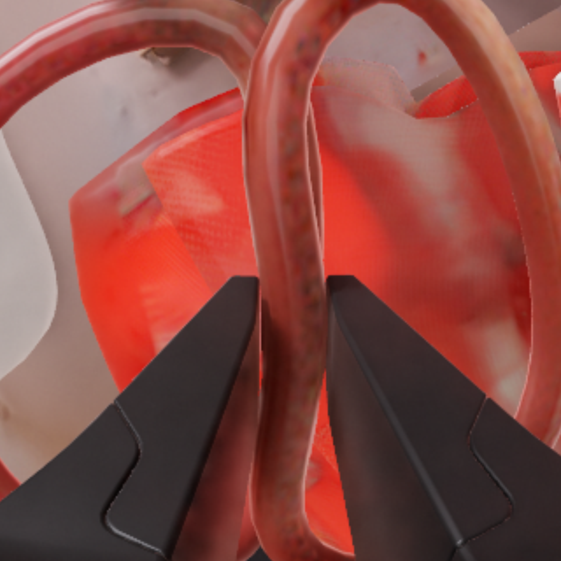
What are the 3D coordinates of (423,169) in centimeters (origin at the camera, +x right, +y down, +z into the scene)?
(5.1, -3.9, 18.9)

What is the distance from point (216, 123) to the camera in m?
0.186

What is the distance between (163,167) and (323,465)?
13.1cm

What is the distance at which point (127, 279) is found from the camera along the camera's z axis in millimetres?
202

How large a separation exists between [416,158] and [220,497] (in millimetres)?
162

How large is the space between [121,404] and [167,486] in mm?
12

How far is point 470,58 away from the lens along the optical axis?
0.224 feet

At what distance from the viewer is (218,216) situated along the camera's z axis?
0.188 meters

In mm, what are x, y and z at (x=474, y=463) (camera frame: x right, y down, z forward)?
(16, 15, 42)

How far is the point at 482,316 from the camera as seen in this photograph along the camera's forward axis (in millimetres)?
187

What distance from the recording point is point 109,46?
0.229 feet

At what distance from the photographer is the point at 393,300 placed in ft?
0.619

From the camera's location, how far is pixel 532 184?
7.2cm

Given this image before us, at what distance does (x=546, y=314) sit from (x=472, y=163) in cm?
12.2

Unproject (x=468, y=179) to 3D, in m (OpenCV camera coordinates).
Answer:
(0.068, -0.035, 0.187)

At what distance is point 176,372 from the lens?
5.5 cm
